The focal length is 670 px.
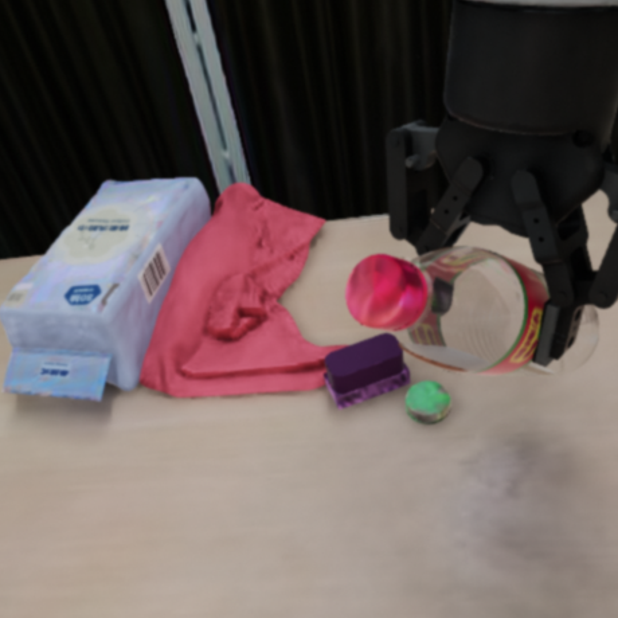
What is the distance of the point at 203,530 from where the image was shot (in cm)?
47.4

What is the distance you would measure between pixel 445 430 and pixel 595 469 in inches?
4.21

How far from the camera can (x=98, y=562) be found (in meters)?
0.467

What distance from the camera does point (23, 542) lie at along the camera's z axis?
1.605 ft

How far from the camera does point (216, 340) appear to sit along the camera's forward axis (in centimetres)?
60.1

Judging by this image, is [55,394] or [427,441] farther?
[55,394]

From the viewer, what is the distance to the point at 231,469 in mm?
510

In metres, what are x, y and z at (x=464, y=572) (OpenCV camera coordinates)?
(0.099, 0.168, 0.421)

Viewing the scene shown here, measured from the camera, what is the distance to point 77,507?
506mm

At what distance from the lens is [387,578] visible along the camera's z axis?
1.397 feet

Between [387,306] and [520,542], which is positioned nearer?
[387,306]

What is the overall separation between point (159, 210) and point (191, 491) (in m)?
0.283

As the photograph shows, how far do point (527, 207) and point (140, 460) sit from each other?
1.189 ft

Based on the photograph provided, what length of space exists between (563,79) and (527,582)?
0.976 ft

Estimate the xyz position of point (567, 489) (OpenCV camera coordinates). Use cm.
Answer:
(17.6, 12.3, 45.4)

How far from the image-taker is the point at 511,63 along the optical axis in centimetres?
27.0

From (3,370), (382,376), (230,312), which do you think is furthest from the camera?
(3,370)

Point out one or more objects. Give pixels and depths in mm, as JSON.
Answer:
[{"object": "purple block", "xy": [345, 383], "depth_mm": 522}, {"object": "red cloth", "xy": [227, 345], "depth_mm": 595}, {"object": "light blue tissue pack", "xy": [94, 340], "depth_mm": 568}, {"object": "small green disc", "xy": [418, 407], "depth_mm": 514}]
